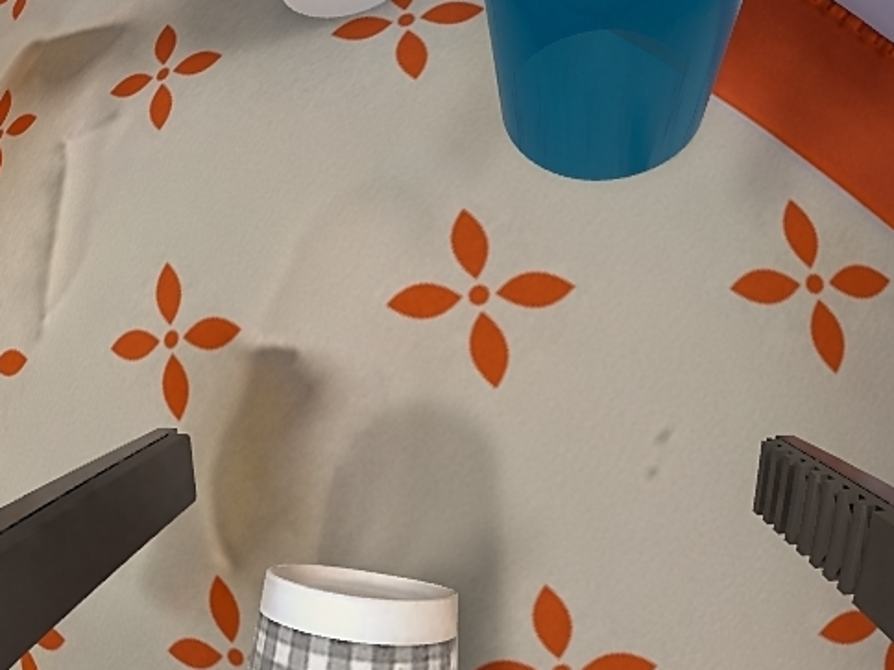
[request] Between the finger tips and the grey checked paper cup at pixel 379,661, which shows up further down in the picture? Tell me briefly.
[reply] The grey checked paper cup at pixel 379,661 is further down in the picture.
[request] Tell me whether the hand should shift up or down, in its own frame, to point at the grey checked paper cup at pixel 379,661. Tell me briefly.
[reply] Go down.
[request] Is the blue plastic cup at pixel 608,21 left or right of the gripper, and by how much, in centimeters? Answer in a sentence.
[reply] Laterally, the blue plastic cup at pixel 608,21 lies away from the gripper tips by 3cm to the right.
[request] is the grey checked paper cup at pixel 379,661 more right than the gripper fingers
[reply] No
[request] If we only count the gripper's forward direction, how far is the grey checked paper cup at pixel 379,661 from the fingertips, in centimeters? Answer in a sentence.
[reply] Depth-wise, along the approach, the grey checked paper cup at pixel 379,661 lies in front of the fingers by 3cm.
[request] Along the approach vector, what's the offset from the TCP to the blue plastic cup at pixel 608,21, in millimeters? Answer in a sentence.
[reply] Along the tool axis, the blue plastic cup at pixel 608,21 sits beyond the tool tip by 37mm.
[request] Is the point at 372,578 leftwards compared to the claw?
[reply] Yes
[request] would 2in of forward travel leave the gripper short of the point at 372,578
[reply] Yes
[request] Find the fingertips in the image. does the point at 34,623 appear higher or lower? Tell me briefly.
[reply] In the image, the point at 34,623 appears lower than the fingertips.
